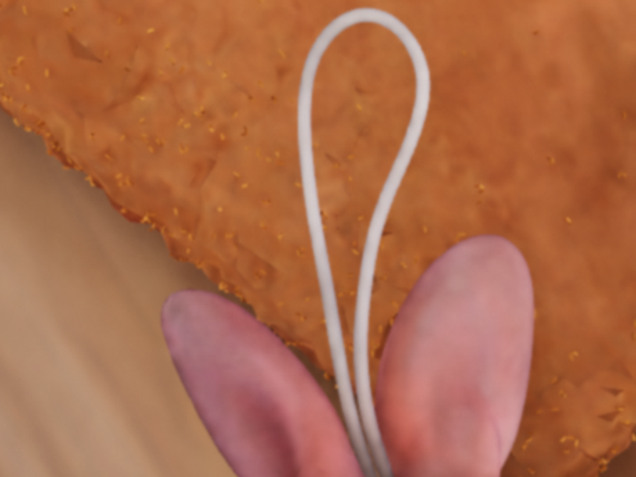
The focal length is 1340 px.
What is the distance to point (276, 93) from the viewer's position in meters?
0.180

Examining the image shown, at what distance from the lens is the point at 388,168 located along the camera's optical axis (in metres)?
0.178

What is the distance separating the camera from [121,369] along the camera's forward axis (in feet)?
0.681

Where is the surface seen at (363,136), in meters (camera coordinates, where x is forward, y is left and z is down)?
(0.179, -0.006, -0.014)

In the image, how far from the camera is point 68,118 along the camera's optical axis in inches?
7.20

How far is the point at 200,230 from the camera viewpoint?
0.185m

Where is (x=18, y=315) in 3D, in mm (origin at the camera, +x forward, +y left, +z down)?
(208, 45, 12)

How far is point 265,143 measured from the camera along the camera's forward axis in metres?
0.179

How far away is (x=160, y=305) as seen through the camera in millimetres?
207

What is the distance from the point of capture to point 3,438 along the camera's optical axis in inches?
8.24

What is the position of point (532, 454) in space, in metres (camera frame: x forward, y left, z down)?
(0.179, -0.029, 0.029)

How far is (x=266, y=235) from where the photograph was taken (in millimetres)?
181
